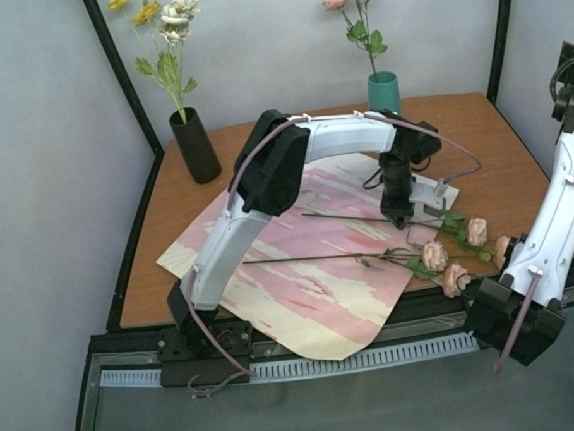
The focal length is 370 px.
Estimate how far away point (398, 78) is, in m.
1.12
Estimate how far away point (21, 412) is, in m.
0.46
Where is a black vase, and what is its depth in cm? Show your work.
Position in the image: (197, 162)
Edges: (180, 152), (209, 138)
Apparent size = √((209 − 180)² + (152 − 138)²) = 32 px
Real size ≈ 8.5 cm
Depth = focal length × real size ÷ apparent size = 370 × 8.5 ÷ 32 = 98.3 cm
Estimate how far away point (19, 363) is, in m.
0.50
